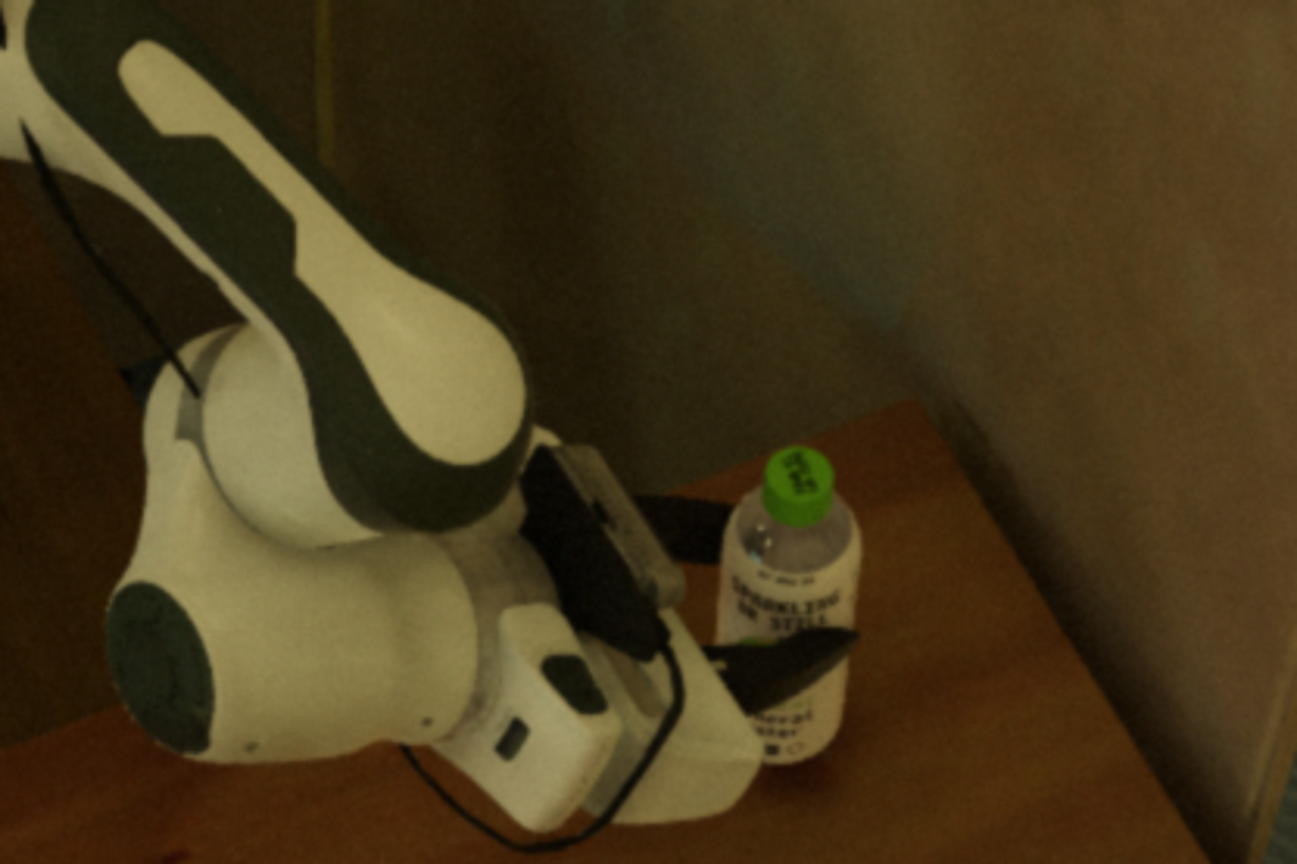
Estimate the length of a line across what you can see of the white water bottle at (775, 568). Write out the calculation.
True span ≈ 6.0 cm
Opposite edges: (720, 564), (857, 575)
Apparent span = √((857 − 720)² + (575 − 564)²) = 137 px
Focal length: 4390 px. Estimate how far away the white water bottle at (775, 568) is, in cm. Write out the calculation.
Depth = focal length × true span / apparent span = 4390 × 6.0 / 137 = 192.3 cm
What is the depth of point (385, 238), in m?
1.69
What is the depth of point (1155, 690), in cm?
210.5
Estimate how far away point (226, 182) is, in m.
1.65
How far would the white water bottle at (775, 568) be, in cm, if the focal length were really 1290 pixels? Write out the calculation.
Depth = focal length × true span / apparent span = 1290 × 6.0 / 137 = 56.5 cm
